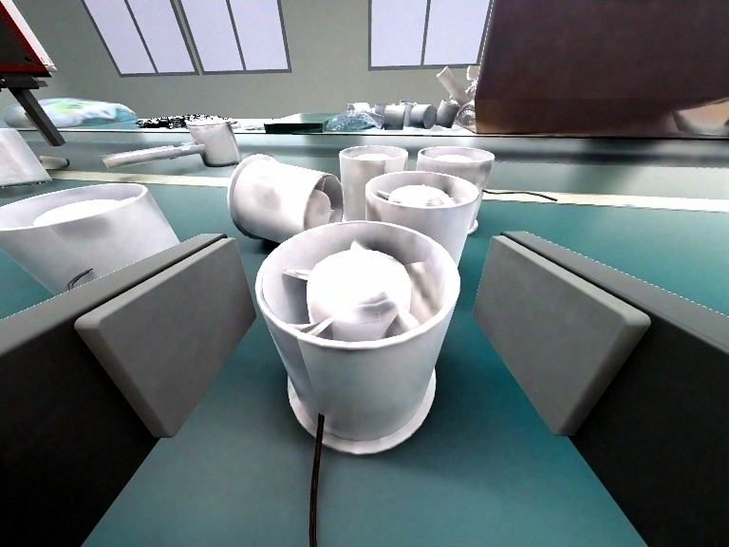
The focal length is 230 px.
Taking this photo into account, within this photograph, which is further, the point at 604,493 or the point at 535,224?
the point at 535,224

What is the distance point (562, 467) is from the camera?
0.07 metres

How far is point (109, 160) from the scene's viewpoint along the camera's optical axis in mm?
267

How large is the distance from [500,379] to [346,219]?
148mm

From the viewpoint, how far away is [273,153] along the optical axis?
0.43m

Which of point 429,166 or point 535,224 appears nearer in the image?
point 429,166

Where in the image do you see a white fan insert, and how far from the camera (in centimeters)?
(382,333), 5.6 centimeters

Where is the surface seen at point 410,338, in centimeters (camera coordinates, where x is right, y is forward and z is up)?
(0.8, 4.2, -1.2)

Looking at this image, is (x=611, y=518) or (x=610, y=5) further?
(x=610, y=5)

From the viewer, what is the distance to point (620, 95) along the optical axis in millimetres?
489

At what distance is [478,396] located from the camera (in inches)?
3.25

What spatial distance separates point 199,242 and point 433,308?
0.06 m

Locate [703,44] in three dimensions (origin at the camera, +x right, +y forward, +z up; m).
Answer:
(0.639, 0.429, 0.431)

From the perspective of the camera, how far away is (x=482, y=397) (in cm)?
8.2

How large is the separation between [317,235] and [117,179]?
0.40m

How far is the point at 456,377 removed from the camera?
88 millimetres

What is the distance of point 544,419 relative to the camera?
0.142 feet

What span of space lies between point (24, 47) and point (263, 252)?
0.41 meters
